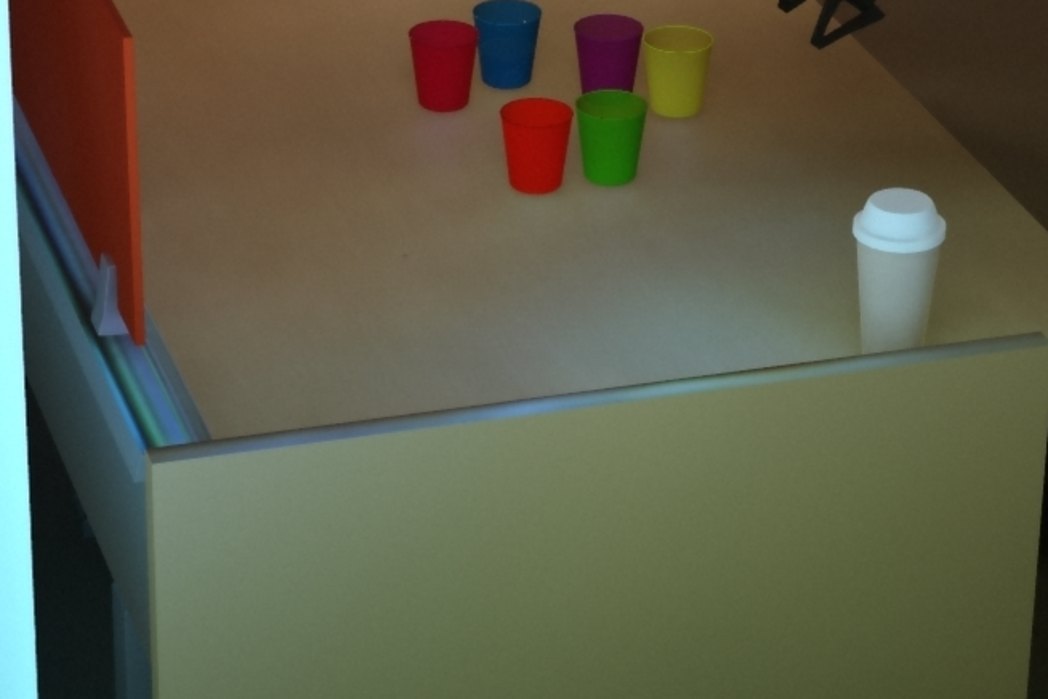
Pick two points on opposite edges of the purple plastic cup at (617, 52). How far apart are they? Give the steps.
Physical size ≈ 6.7 cm
Edges: (577, 54), (639, 52)
Apparent size = √((639 - 577)² + (54 - 52)²) = 62 px
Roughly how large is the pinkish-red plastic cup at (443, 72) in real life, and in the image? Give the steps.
Physical size ≈ 10.5 cm
Edges: (443, 19), (443, 112)
Apparent size = 112 - 19 = 93 px
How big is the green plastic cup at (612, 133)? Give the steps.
Physical size ≈ 10.5 cm
Edges: (612, 90), (612, 185)
Apparent size = 185 - 90 = 95 px
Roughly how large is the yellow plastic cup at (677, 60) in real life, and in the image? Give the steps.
Physical size ≈ 10.5 cm
Edges: (677, 26), (677, 118)
Apparent size = 118 - 26 = 92 px
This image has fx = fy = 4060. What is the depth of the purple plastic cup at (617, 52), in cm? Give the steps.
Distance = focal length · physical size / apparent size = 4060 · 6.7 / 62 = 438.7 cm
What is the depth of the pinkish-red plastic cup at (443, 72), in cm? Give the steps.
Distance = focal length · physical size / apparent size = 4060 · 10.5 / 93 = 458.4 cm
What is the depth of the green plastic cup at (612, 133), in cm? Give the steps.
Distance = focal length · physical size / apparent size = 4060 · 10.5 / 95 = 448.7 cm
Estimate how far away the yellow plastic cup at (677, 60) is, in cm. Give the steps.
Distance = focal length · physical size / apparent size = 4060 · 10.5 / 92 = 463.4 cm
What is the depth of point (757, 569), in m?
3.779
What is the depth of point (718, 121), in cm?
439.3
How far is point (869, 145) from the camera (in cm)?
434.5
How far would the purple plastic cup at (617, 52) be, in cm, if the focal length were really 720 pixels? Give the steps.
Distance = focal length · physical size / apparent size = 720 · 6.7 / 62 = 77.8 cm
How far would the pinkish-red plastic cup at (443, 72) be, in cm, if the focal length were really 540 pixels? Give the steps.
Distance = focal length · physical size / apparent size = 540 · 10.5 / 93 = 61.0 cm
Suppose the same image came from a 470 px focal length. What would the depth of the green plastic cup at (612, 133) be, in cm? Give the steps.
Distance = focal length · physical size / apparent size = 470 · 10.5 / 95 = 51.9 cm
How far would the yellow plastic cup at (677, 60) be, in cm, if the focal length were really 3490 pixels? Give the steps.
Distance = focal length · physical size / apparent size = 3490 · 10.5 / 92 = 398.3 cm
